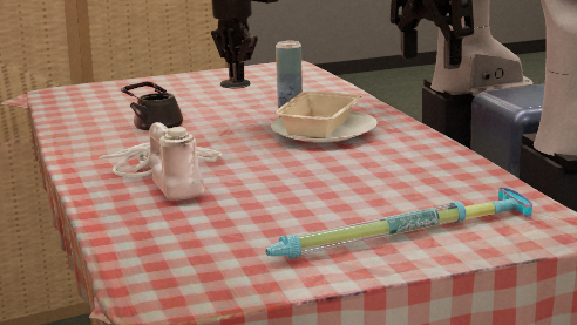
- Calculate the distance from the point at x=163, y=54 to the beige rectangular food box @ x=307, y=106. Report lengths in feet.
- 3 ft
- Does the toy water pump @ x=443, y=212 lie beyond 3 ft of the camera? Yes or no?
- yes
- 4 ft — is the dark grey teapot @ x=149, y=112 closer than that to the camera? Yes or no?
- no
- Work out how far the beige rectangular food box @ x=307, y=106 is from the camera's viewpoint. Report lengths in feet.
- 6 ft
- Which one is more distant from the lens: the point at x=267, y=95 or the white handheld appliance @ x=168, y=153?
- the point at x=267, y=95
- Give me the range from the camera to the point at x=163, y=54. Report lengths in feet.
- 9 ft
